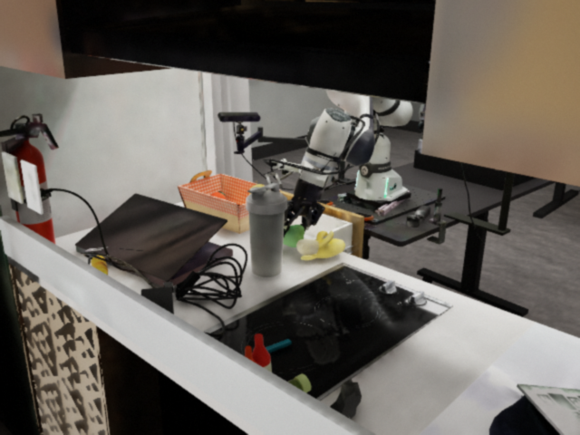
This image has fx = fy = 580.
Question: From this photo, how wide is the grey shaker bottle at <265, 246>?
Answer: ~0.08 m

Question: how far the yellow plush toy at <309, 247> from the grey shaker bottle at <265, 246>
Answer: ~0.15 m

